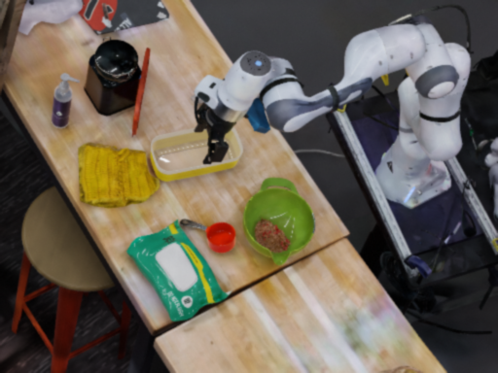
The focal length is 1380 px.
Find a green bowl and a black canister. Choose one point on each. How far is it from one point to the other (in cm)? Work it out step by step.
Green bowl: at (281, 215), depth ≈ 359.9 cm
Black canister: at (120, 89), depth ≈ 359.3 cm
Offset across the image ≈ 53.1 cm
Depth offset = 359.9 - 359.3 = 0.6 cm
Distance = sqrt(offset across the image^2 + depth offset^2) = sqrt(53.1^2 + 0.6^2) = 53.1 cm
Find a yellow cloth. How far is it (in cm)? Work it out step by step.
Location: (105, 164)
Opposite edges: (79, 175), (151, 175)
Apparent size = 151 - 79 = 72 px
Physical size ≈ 18.8 cm
Distance = focal length * physical size / apparent size = 1380 * 18.8 / 72 = 360.3 cm
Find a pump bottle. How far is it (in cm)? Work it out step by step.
Location: (60, 107)
Opposite edges: (52, 106), (70, 108)
Apparent size = sqrt((70 - 52)^2 + (108 - 106)^2) = 18 px
Physical size ≈ 4.7 cm
Distance = focal length * physical size / apparent size = 1380 * 4.7 / 18 = 360.3 cm
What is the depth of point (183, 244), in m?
3.46
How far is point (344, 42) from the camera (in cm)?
519.5
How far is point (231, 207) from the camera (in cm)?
360.3
